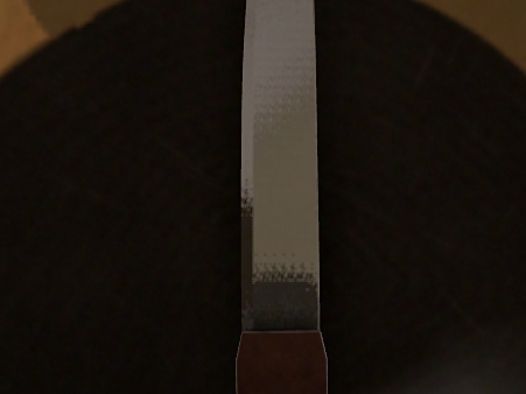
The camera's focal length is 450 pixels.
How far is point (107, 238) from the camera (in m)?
0.114
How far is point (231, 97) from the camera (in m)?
0.118
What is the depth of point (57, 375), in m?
0.112
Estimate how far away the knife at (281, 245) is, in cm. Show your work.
Real size ≈ 1.4 cm
Edge pixels: (241, 246), (318, 245)
Size in pixels = sqrt((318 - 241)^2 + (246 - 245)^2) = 77 px
Depth = focal length * real size / size in pixels = 450 * 1.4 / 77 = 8.2 cm
